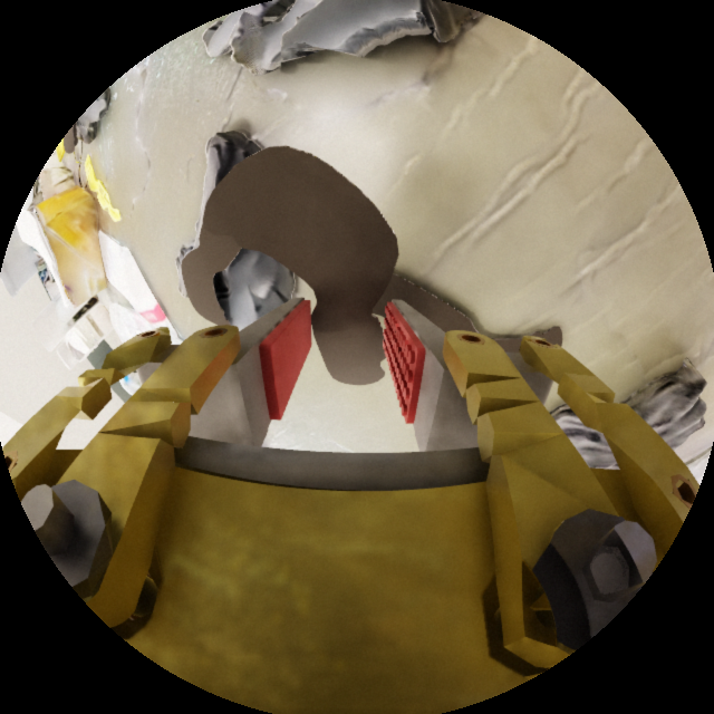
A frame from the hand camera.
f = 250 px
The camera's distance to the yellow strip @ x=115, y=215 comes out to 7.3 inches.
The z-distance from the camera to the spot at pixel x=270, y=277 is 6.6 inches.
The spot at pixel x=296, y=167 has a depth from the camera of 2.2 inches.
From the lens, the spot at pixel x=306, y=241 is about 3.1 inches away.
